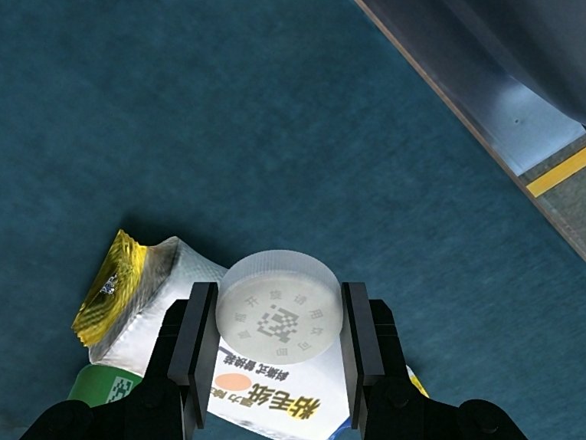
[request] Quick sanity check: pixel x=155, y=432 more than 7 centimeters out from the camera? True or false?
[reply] true
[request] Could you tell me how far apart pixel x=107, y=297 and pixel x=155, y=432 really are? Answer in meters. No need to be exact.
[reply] 0.24 meters
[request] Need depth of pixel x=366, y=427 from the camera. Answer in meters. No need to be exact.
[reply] 0.10 meters
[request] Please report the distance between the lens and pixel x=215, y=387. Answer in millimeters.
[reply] 306 millimeters
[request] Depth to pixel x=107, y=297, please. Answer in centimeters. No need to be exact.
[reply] 32 centimeters
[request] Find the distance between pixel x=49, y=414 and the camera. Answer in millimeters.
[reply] 101 millimeters
